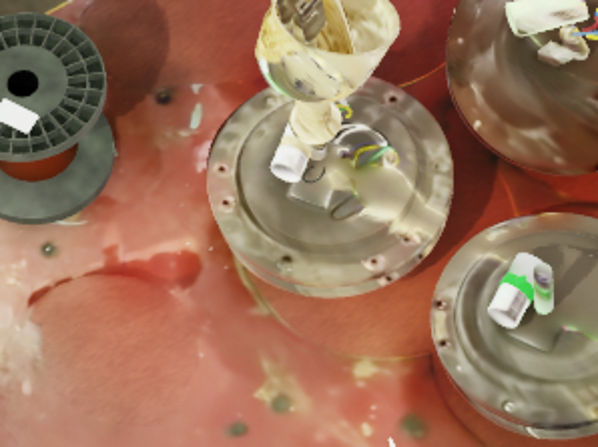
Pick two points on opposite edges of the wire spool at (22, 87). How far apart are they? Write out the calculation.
Actual size ≈ 19.4 cm
Opposite edges: (8, 14), (50, 222)
Size in pixels = √((50 - 8)² + (222 - 14)²) = 212 px
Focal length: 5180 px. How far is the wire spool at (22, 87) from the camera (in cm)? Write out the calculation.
Depth = focal length × actual size / size in pixels = 5180 × 19.4 / 212 = 474.0 cm
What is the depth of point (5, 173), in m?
4.71
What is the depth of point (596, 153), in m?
4.69
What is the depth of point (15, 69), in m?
4.64
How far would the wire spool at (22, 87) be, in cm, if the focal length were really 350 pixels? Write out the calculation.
Depth = focal length × actual size / size in pixels = 350 × 19.4 / 212 = 32.0 cm
